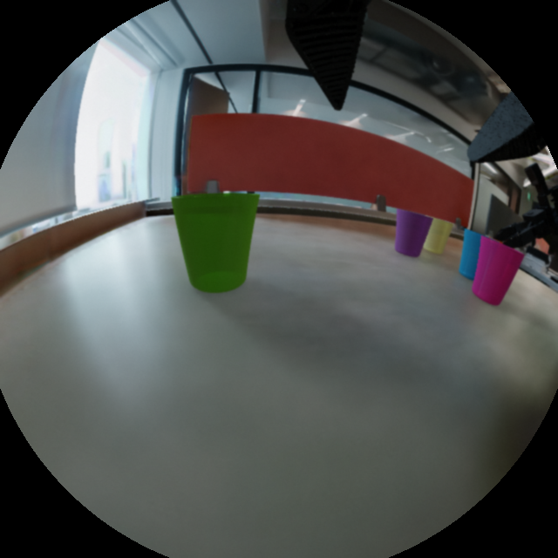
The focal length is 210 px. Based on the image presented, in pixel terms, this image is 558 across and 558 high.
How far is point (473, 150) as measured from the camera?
0.071m

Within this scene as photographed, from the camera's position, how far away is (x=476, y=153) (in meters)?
0.069

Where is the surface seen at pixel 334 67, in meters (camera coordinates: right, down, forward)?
(0.022, -0.083, 0.048)

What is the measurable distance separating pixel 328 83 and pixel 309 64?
0.041 ft

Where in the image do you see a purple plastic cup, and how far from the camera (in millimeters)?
[413, 242], 327 millimeters

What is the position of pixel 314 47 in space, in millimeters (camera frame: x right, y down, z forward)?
(13, -86, 41)

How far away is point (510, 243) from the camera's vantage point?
0.764 feet

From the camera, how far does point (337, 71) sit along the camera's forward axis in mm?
50

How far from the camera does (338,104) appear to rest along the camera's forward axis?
70mm

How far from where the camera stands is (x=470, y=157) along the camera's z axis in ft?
0.248

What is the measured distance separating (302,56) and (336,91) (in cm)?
2.4

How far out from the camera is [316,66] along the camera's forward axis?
0.165ft

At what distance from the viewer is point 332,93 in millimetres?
64

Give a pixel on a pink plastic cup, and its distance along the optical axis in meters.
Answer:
(490, 276), 0.172 meters

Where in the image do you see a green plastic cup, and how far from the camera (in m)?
(211, 254), 0.155 m
